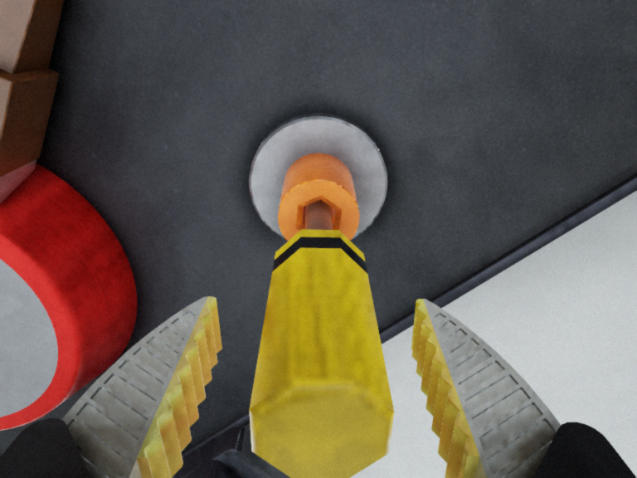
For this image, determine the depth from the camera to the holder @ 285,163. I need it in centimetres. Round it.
Roughly 18 centimetres from the viewpoint.

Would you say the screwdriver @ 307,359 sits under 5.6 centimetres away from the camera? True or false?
false

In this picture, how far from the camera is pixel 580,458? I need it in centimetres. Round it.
It's about 6 centimetres away.

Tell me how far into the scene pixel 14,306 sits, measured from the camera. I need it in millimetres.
I'd say 178 millimetres.

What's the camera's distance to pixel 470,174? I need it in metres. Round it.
0.19 metres, roughly.

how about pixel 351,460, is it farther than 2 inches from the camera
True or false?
true

